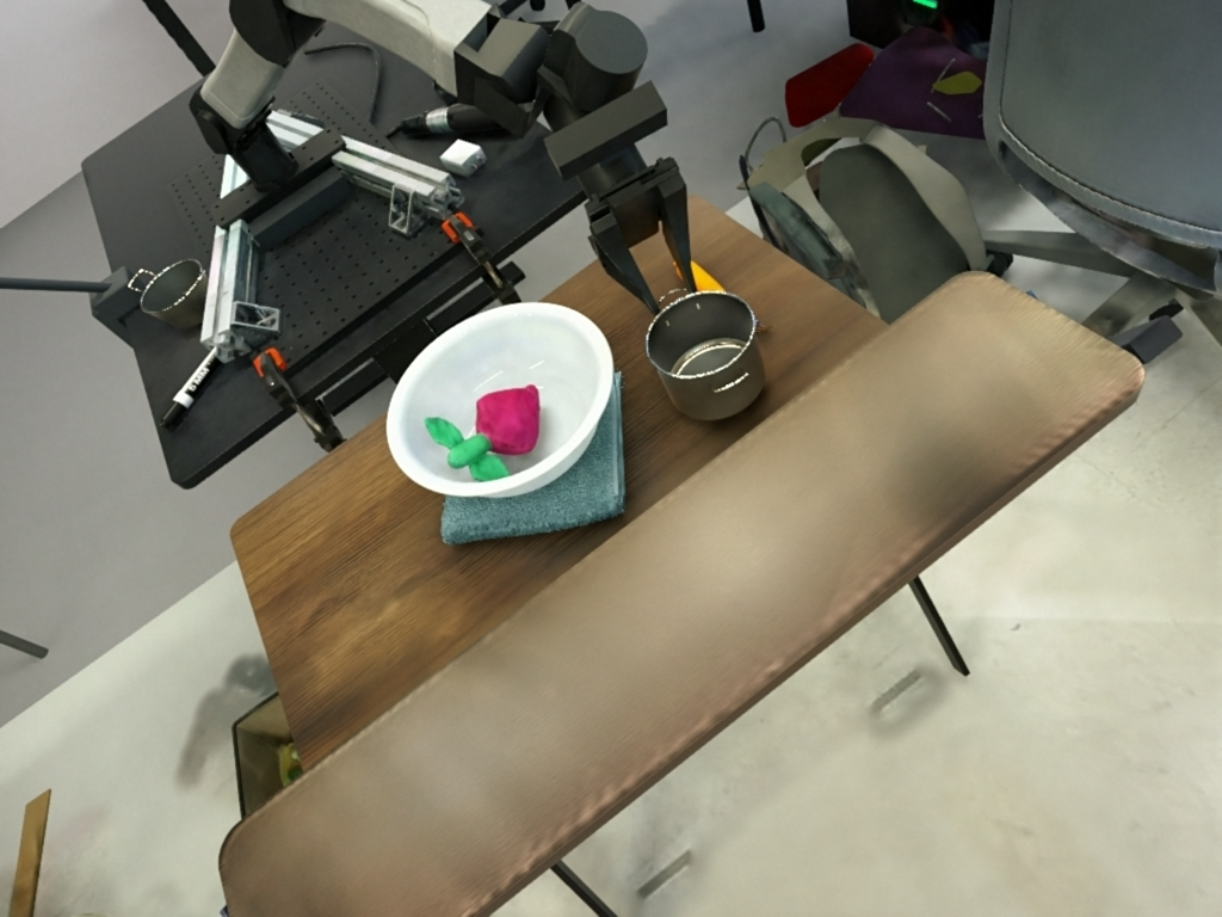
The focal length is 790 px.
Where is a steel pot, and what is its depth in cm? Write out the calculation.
Pixel: (699, 348)
Edge pixels: (691, 293), (717, 419)
Span in pixels = sqrt((717 - 691)^2 + (419 - 293)^2) = 129 px
Real span ≈ 11.2 cm
Distance = focal length * real span / span in pixels = 790 * 11.2 / 129 = 68.6 cm
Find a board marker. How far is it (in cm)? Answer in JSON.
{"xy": [174, 410], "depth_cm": 92.1}
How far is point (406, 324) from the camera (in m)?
0.896
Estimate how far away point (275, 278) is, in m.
1.006
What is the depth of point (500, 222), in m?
0.931
